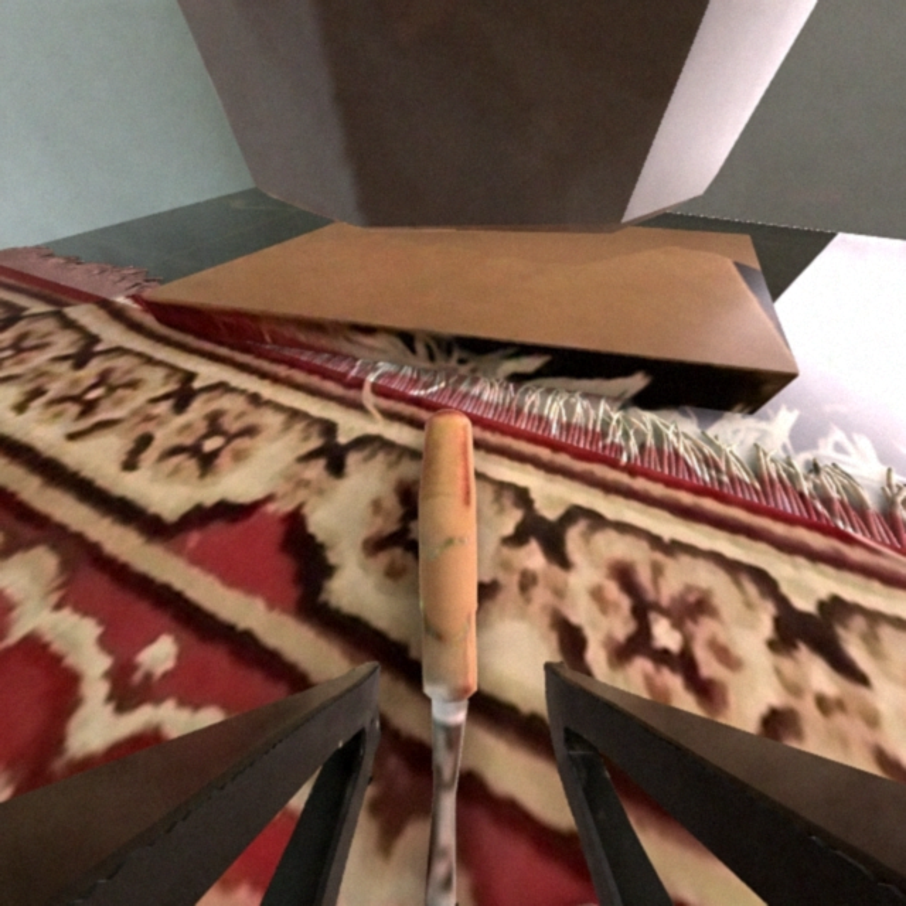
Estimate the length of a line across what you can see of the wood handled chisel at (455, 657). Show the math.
Actual size ≈ 1.8 cm
Edge pixels: (423, 657), (477, 657)
Apparent size = 477 − 423 = 54 px
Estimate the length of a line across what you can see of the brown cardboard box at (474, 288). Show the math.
Actual size ≈ 44.0 cm
Edge pixels: (242, 257), (782, 329)
Apparent size = √((782 − 242)² + (329 − 257)²) = 545 px
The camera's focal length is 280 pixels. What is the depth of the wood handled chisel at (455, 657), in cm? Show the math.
Distance = focal length × actual size / apparent size = 280 × 1.8 / 54 = 9.3 cm
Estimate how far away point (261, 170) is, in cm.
2.0
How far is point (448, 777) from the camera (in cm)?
8.0
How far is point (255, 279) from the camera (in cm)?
23.6
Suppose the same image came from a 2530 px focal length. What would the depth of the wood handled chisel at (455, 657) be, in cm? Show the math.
Distance = focal length × actual size / apparent size = 2530 × 1.8 / 54 = 84.3 cm
